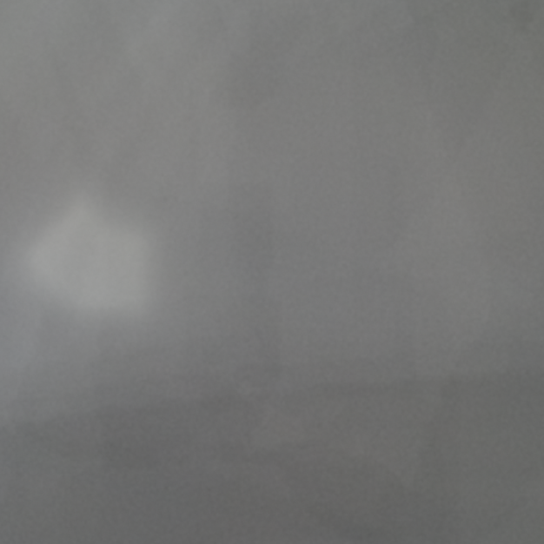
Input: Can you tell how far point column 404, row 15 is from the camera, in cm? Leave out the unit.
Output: 8.8
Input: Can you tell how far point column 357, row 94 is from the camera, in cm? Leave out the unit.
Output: 8.9
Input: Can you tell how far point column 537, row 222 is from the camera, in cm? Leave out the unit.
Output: 9.1
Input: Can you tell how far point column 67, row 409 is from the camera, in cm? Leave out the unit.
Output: 9.1
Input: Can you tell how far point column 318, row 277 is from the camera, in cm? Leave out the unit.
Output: 9.1
